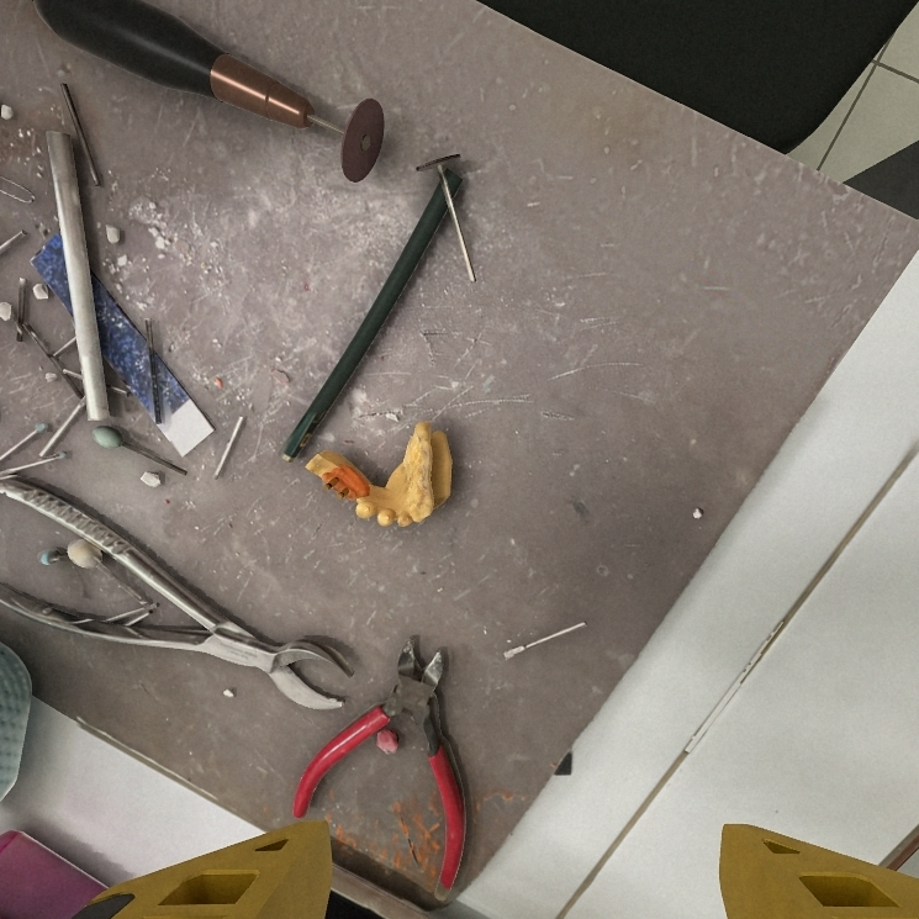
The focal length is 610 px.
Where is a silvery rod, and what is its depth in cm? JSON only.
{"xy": [75, 260], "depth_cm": 25.1}
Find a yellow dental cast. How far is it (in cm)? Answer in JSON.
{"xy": [405, 505], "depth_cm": 24.7}
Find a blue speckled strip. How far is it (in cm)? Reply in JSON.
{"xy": [132, 368], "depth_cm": 26.9}
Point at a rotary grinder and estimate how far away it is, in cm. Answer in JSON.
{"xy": [111, 36], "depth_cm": 21.0}
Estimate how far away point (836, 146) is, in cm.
81.0
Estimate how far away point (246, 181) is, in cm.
24.0
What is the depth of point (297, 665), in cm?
29.9
